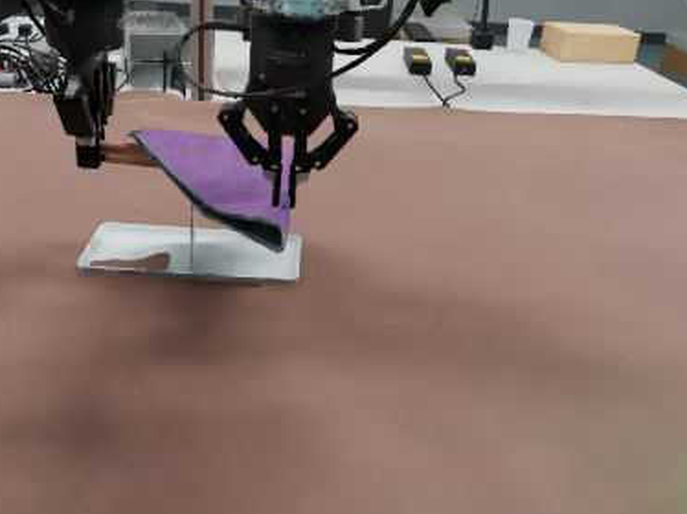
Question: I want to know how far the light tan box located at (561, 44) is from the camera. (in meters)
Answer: 1.97 m

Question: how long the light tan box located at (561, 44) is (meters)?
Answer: 0.26 m

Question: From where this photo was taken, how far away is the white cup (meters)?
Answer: 2.00 m

